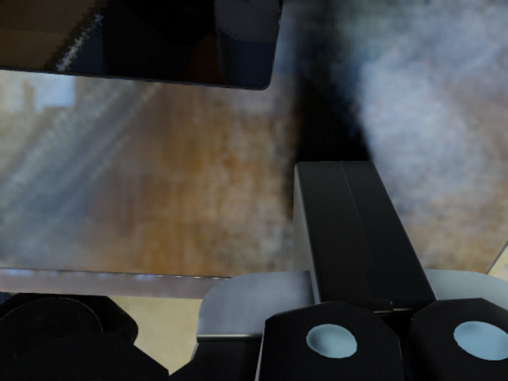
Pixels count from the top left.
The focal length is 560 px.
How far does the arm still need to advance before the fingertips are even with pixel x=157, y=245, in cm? Approximately 0.5 cm.
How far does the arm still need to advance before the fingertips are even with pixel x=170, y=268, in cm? Approximately 0.7 cm.
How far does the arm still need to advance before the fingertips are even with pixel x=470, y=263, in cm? Approximately 0.9 cm.
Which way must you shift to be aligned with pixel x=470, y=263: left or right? Right.
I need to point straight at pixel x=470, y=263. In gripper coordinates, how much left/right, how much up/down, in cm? 2.9 cm to the right and 1.5 cm down.
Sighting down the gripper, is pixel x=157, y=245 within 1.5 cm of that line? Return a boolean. False
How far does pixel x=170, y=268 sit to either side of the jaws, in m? 0.028 m to the left.
